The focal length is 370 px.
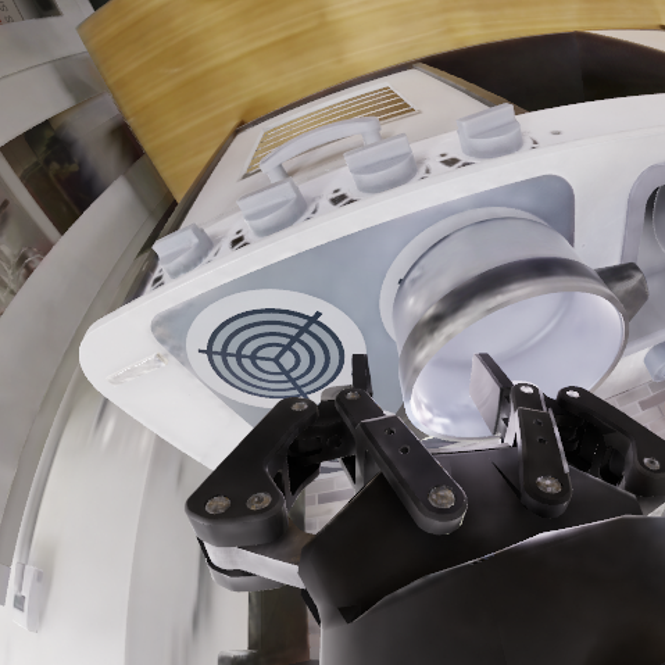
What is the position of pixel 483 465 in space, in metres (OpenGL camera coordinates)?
(0.038, -0.034, -0.085)

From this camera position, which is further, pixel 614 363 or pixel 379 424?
pixel 614 363

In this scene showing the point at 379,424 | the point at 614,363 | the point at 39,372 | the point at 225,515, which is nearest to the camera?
the point at 225,515

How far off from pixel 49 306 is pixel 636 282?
0.638m

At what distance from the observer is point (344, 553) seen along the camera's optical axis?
0.207 ft

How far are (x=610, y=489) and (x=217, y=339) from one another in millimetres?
211

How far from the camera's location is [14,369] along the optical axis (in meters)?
0.362

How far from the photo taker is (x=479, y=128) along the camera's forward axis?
18.2 cm

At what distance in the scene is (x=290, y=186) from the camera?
20.7 centimetres

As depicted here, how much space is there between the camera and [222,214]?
0.287 metres

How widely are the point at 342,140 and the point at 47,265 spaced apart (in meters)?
0.470

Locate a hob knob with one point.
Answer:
(372, 165)

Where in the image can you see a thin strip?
(142, 367)

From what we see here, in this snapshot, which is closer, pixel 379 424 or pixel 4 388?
pixel 379 424

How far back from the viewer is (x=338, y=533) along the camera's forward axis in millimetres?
68

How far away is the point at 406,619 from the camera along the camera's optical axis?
0.117 ft

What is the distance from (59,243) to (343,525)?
24.70 inches

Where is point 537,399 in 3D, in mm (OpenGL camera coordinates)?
(69, -22, -112)

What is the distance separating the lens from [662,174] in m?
0.137
